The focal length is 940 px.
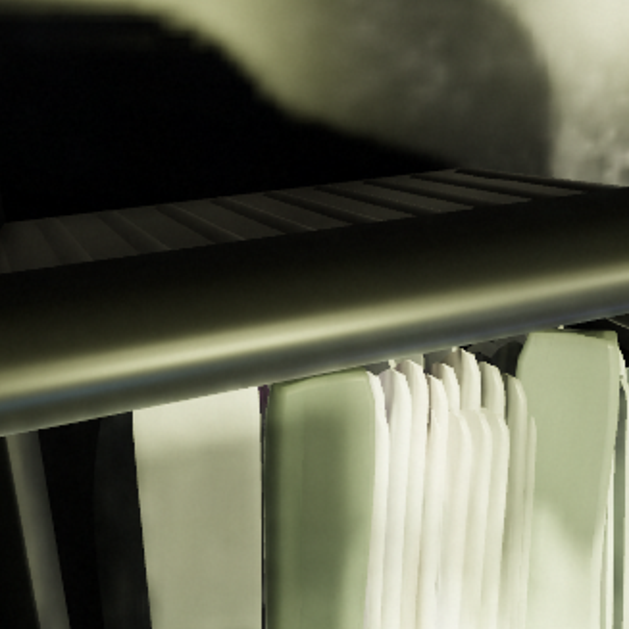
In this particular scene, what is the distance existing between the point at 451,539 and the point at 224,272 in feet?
0.23

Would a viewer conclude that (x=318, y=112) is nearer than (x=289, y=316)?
No

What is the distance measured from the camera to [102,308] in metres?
0.05

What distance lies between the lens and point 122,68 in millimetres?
116

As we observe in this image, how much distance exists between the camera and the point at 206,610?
9.9 cm

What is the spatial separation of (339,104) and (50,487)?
6.5cm

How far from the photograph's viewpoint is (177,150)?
4.81 inches

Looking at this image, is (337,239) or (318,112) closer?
(337,239)

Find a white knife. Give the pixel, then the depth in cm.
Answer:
[206,531], 9.6 cm

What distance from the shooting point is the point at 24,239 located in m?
0.10

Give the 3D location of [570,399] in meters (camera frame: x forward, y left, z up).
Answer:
(0.111, -0.030, -0.010)

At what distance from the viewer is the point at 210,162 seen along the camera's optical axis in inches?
4.90

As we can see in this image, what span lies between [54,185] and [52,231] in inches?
0.74

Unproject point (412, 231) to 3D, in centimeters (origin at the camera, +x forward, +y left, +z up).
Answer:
(5.9, -0.6, 0.5)

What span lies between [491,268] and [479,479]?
6.0 centimetres

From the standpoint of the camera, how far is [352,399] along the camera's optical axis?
0.10 m

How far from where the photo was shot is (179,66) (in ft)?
0.39

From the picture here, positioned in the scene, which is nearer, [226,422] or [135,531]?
[226,422]
